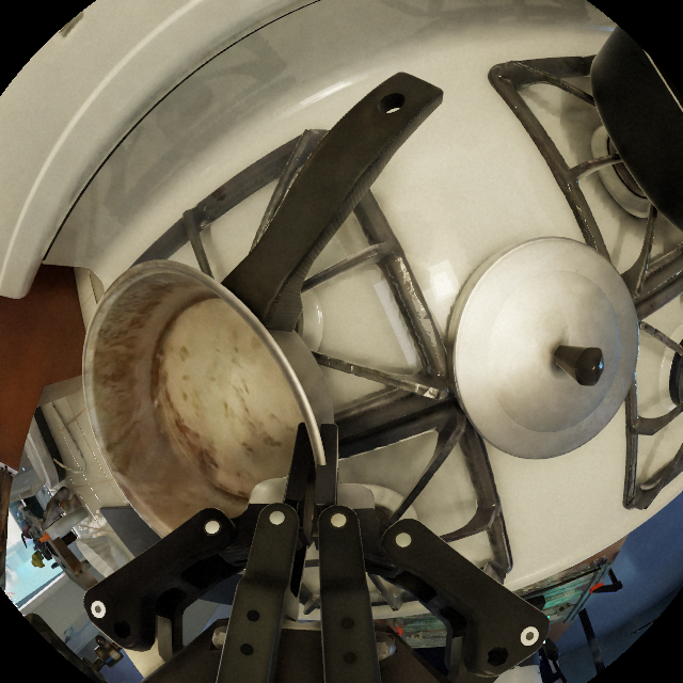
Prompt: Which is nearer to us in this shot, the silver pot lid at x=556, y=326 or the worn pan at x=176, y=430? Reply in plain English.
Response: The nearer to the camera, of the silver pot lid at x=556, y=326 and the worn pan at x=176, y=430, is the silver pot lid.

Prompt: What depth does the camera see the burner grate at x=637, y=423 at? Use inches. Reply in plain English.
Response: The z-distance from the camera to the burner grate at x=637, y=423 is 6.1 in.

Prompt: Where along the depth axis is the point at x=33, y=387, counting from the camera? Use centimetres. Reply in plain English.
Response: The distance between the lens and the point at x=33, y=387 is 17.2 cm.

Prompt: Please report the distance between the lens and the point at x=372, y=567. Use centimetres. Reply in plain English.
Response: The point at x=372, y=567 has a depth from the camera of 6.9 cm.

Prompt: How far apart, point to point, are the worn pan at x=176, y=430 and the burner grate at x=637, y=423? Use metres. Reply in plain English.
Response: A string stretched from the worn pan at x=176, y=430 to the burner grate at x=637, y=423 would measure 0.388 m.

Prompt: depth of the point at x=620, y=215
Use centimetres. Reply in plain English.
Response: Seen from the camera, the point at x=620, y=215 lies at a depth of 16.3 cm.

